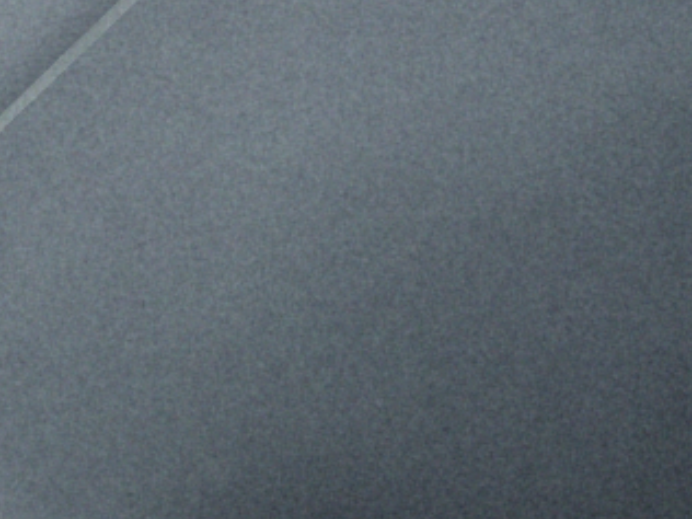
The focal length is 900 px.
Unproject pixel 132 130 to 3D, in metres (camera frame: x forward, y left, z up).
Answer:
(0.078, 0.017, 0.011)

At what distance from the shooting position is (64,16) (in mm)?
84

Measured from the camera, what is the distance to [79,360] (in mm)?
93

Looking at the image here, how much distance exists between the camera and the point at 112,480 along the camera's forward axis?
0.101 m

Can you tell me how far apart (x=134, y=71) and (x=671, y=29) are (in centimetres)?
4.2

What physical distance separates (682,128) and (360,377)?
0.039 metres

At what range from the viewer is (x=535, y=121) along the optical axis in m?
0.071

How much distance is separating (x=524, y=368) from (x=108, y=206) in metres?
0.040

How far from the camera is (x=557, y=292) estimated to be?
0.080 metres

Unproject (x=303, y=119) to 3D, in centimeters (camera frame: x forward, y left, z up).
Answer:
(7.5, 0.3, 1.1)

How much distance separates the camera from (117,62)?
75 millimetres

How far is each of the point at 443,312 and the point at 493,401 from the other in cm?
1.2

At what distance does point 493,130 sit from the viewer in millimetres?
72

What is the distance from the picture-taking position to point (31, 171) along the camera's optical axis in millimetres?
81

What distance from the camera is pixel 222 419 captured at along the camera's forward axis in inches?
3.71

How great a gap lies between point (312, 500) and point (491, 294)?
0.110ft

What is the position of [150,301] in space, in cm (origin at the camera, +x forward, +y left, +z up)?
(8.7, 1.8, -0.4)
